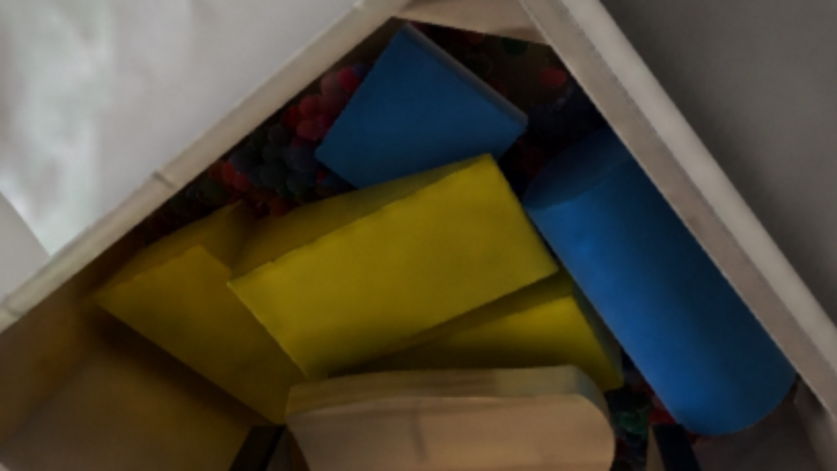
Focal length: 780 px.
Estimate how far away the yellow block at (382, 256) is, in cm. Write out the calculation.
True size ≈ 5.9 cm
Opposite edges: (253, 313), (517, 198)
Size in the image = √((517 − 253)² + (313 − 198)²) = 288 px
Depth = focal length × true size ÷ size in the image = 780 × 5.9 ÷ 288 = 16.0 cm
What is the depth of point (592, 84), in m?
0.104
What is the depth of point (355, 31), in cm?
10.5
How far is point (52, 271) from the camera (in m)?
0.123
